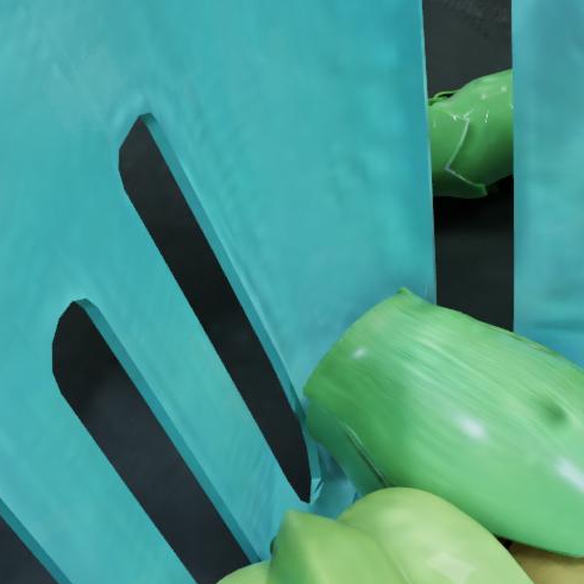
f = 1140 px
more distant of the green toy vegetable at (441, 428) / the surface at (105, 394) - the surface at (105, 394)
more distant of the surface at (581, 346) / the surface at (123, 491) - the surface at (581, 346)
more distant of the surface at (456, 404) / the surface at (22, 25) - the surface at (456, 404)
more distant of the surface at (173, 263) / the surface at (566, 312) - the surface at (173, 263)
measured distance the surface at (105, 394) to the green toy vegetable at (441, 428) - 9.7 cm
